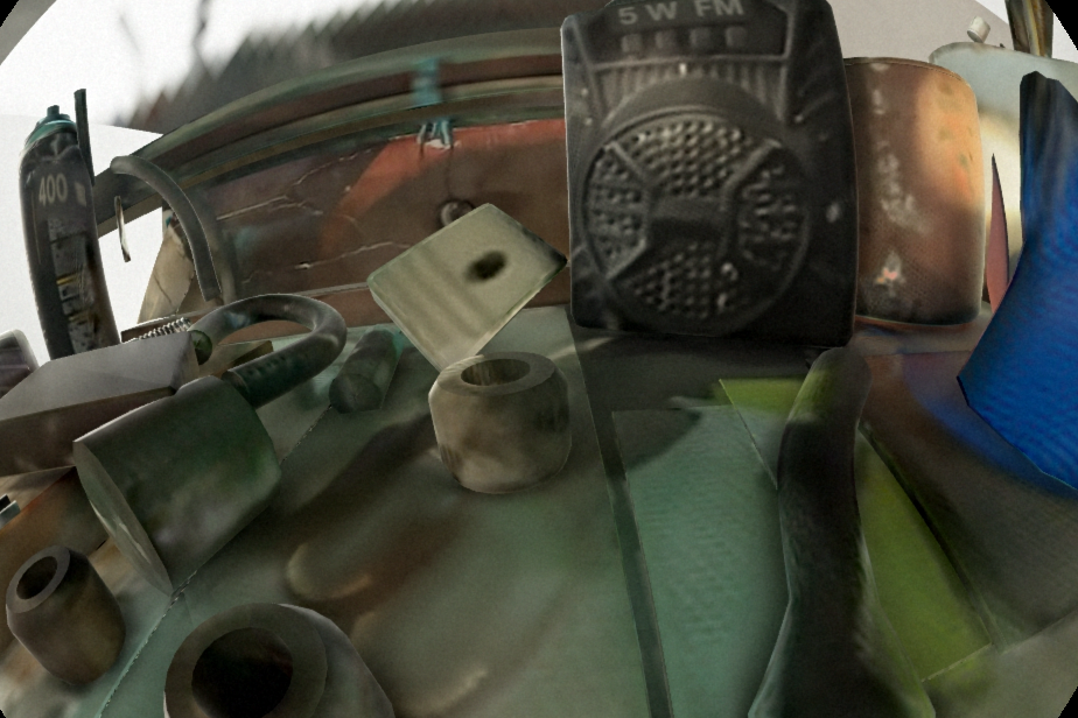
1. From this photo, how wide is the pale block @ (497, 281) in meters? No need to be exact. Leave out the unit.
0.03
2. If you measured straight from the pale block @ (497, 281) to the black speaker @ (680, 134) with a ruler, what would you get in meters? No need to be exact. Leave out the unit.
0.08
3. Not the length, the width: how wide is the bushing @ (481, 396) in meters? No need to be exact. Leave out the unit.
0.02
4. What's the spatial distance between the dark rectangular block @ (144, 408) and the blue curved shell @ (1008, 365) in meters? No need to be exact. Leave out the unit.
0.14
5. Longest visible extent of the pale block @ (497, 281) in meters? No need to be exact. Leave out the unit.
0.04
